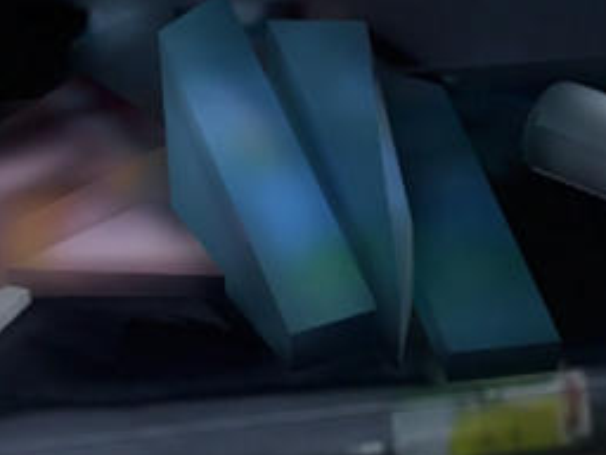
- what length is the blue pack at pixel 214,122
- About 0.181 m
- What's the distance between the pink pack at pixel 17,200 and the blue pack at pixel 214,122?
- About 0.111 m
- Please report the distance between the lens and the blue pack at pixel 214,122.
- About 0.581 m
